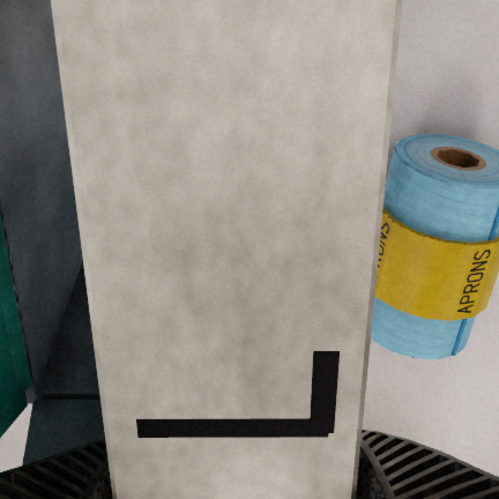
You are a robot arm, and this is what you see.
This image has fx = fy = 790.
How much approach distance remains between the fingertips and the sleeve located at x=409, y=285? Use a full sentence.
In the pointing direction, the distance still to close between the jaws and the sleeve is 0.237m.
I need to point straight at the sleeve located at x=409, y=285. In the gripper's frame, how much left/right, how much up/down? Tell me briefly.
Shift 0.089m right and 0.055m down.
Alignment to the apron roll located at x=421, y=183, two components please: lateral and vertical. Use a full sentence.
The gripper is lined up with the apron roll located at x=421, y=183 once it moves 0.090m right and 0.002m up.
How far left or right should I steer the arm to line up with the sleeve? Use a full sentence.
Compared with the fingertips, the sleeve sits off to the side by 0.089m right.
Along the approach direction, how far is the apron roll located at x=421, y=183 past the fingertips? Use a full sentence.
Measured along the approach axis, the fingertips are short of the apron roll located at x=421, y=183 by 0.233m.
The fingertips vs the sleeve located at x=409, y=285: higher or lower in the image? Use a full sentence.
The fingertips are lower in the image.
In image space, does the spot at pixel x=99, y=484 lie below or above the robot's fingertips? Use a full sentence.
In the picture, the spot at pixel x=99, y=484 is below the robot's fingertips.
